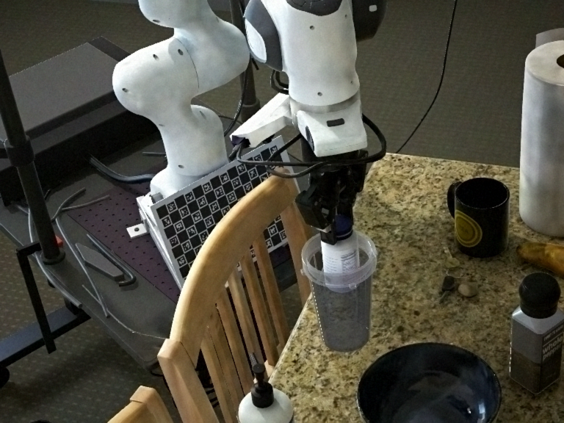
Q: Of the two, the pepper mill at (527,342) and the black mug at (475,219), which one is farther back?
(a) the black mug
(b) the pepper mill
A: (a) the black mug
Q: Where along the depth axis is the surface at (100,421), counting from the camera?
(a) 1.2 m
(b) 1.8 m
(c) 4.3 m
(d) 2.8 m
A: (d) 2.8 m
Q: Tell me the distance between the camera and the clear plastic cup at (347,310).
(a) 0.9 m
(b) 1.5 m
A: (b) 1.5 m
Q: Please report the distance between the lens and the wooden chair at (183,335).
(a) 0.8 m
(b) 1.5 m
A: (b) 1.5 m
